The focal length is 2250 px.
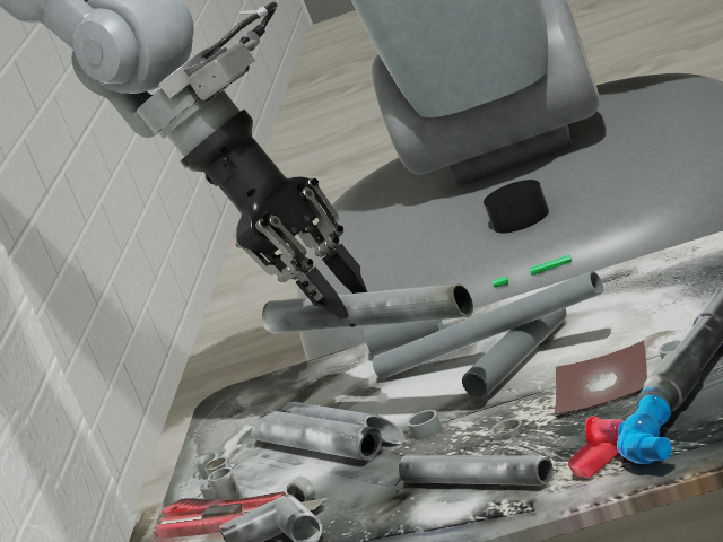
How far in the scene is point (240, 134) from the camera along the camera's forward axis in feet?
6.180

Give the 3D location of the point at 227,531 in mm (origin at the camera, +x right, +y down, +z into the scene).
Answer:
(-107, 207, 1794)

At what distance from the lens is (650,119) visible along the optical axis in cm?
241.2

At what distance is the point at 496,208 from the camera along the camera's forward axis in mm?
2246

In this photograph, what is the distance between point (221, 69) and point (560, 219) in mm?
519

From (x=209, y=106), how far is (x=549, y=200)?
52.2 centimetres

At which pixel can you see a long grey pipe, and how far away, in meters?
(486, 329), 1.957 meters

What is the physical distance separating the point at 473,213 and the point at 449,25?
0.682ft

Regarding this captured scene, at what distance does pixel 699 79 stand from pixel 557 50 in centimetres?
25.4

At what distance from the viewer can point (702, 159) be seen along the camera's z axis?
88.96 inches

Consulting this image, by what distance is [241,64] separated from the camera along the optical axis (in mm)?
1851

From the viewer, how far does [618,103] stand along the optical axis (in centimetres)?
249.9

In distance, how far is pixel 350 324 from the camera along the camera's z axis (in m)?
1.906

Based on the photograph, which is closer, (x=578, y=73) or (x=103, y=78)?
(x=103, y=78)

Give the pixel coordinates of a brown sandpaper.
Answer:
(568,400)

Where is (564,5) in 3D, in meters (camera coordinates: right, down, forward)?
(0.211, -0.277, 2.351)

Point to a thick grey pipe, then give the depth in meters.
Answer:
(379,309), 1.880 meters

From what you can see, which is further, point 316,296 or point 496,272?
point 496,272

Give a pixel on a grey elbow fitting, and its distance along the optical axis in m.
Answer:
(289, 512), 1.779 m

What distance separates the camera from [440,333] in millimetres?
1985

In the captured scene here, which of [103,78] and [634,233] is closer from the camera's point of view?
[103,78]
